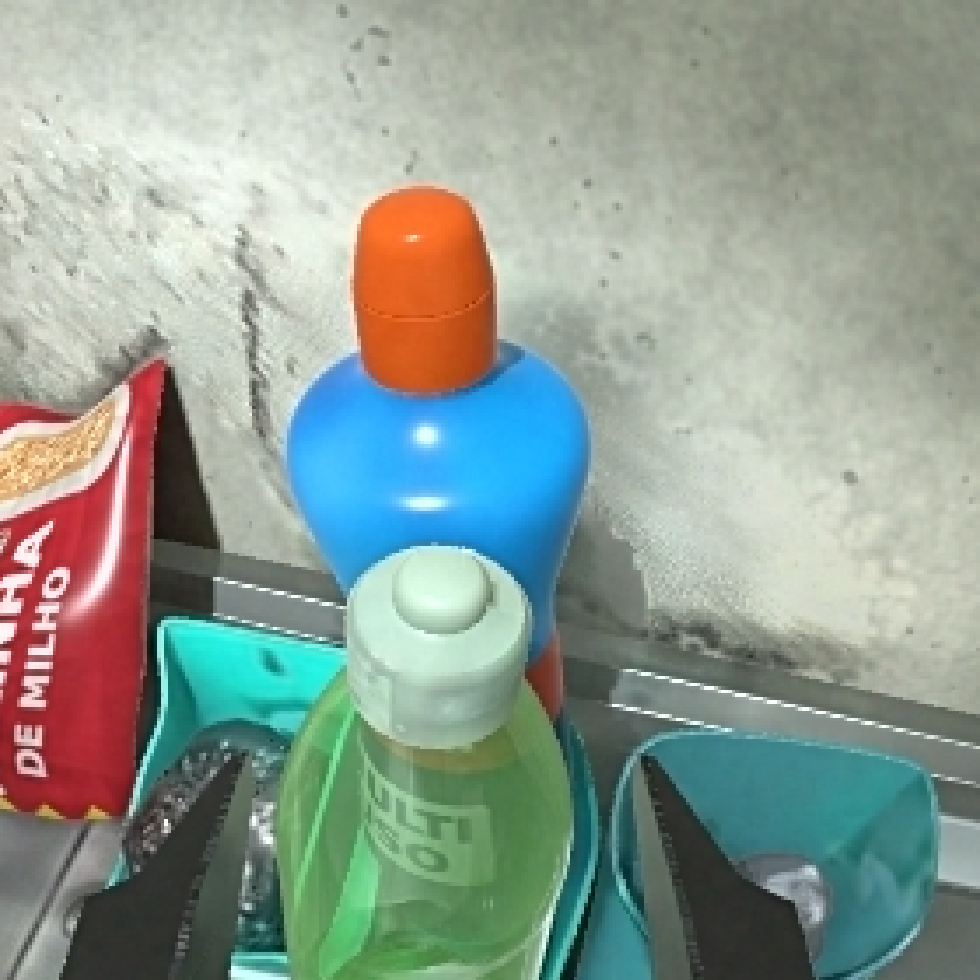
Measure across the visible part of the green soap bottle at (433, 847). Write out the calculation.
Physical size ≈ 5.5 cm
Opposite edges: (277, 807), (562, 880)
Size in the image = √((562 − 277)² + (880 − 807)²) = 294 px
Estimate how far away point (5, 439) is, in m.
0.422
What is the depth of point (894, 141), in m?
0.271
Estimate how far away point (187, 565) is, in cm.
46.8
